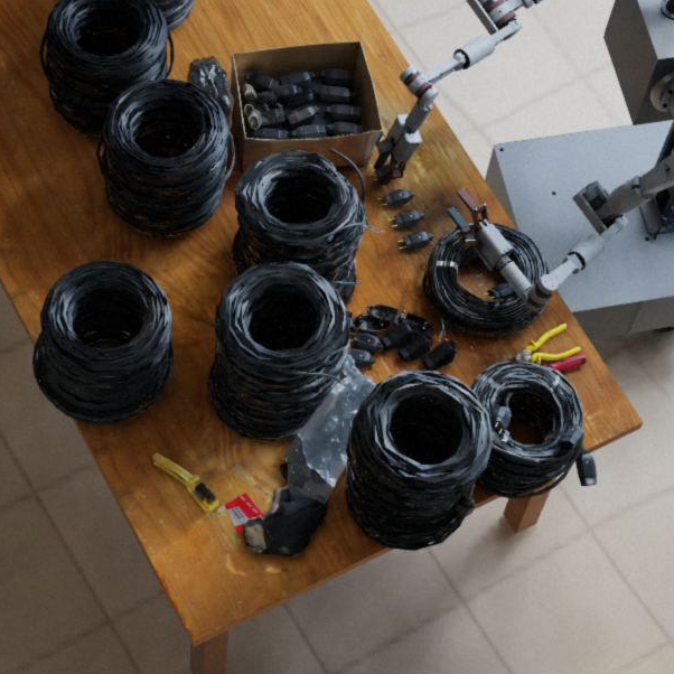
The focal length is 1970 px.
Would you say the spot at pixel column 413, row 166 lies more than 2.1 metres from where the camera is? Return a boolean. True
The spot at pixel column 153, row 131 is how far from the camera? 4.81 metres.
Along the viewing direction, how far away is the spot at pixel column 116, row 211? The spot at pixel column 116, row 211 sits about 4.81 metres away.
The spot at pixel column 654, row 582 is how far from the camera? 5.35 metres, roughly.
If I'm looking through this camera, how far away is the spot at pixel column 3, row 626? 5.16 metres or so.
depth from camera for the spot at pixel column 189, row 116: 4.73 metres.
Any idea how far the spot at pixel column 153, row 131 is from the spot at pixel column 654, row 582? I'd say 1.84 metres.
